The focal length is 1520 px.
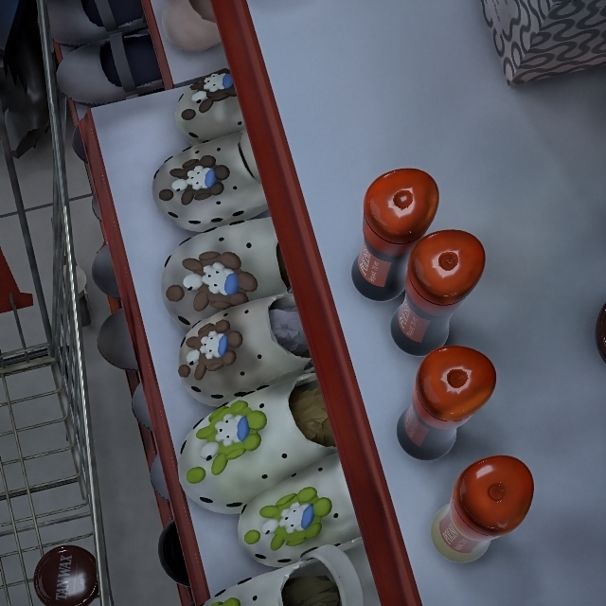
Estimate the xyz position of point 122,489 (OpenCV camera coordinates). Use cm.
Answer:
(-24.0, 24.7, 202.3)

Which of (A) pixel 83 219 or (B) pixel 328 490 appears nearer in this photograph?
(B) pixel 328 490

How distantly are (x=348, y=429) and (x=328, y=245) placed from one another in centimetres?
12.2

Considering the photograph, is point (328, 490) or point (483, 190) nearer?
point (483, 190)

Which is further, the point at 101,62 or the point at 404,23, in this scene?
the point at 101,62

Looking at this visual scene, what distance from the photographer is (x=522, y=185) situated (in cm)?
102.7

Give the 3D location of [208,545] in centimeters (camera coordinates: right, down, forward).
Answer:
(-8.0, 20.6, 129.2)

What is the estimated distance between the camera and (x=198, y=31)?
141.3cm

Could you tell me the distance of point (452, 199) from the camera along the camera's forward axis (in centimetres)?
102.1

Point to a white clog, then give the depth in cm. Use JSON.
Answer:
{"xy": [213, 478], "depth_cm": 126.4}

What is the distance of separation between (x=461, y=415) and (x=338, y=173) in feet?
0.797

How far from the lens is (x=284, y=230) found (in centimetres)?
103.4

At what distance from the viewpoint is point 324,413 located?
1269 millimetres

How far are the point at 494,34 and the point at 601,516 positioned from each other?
33.7cm

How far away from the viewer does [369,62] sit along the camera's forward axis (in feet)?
3.444

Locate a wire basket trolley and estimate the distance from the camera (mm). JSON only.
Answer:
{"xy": [74, 318], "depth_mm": 1269}

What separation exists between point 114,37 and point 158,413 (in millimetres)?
602

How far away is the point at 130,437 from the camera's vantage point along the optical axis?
2.045 meters

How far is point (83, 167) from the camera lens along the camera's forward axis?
2.162 meters
